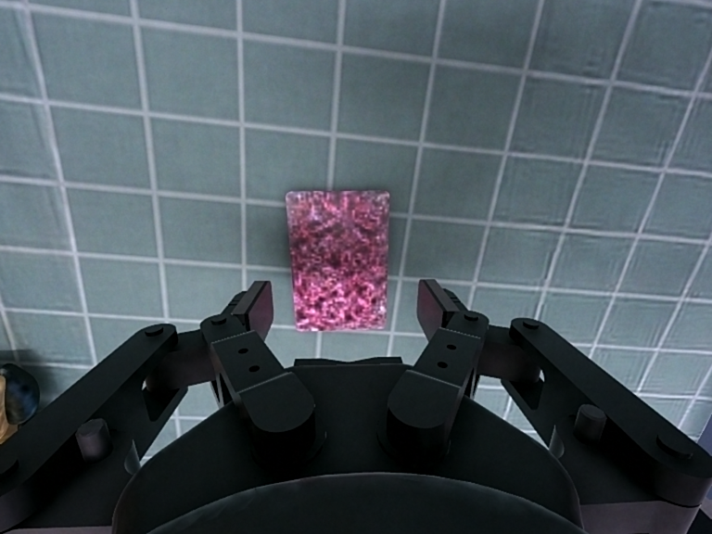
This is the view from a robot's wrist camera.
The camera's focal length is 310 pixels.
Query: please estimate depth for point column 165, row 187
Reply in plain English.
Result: Close to 6.6 inches.
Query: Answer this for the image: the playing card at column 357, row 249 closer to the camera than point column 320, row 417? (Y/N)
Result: N.
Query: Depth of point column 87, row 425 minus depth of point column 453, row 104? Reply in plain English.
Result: -3.8 inches.
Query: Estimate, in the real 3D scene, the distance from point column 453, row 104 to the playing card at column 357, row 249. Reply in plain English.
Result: The distance is about 3.6 inches.
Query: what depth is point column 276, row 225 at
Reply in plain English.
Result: It's roughly 7.0 inches from the lens.
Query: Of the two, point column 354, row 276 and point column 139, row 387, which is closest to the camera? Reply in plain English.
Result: I'd say point column 139, row 387.
